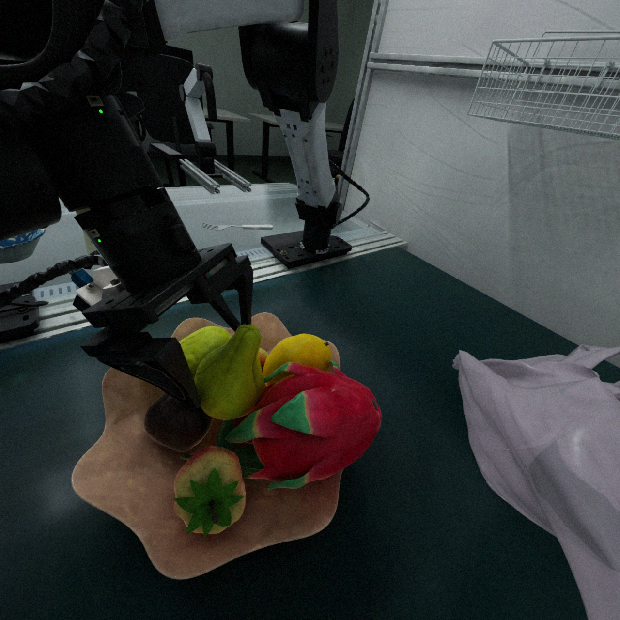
1. In this image, which is closer: the red dragon fruit near [327, 410] or the white wire basket near [608, 135]?
red dragon fruit
2. I'd like the distance from the camera to the spot at pixel [437, 115]. (in metres)
0.638
3. quick check: the strawberry near [215, 503] or the green pear near [233, 372] closer to cam?
strawberry
4. Depth to the spot at pixel [360, 324], please. (in metres)
0.472
5. What is the depth value of the spot at pixel [175, 611], in metres?
0.193
6. What's the depth of the spot at pixel [23, 105] in this frame, in metres?
0.094
7. Tell me how far it is between the green pear near [233, 372] and the strawberry near [215, 503]. (in metres)
0.089
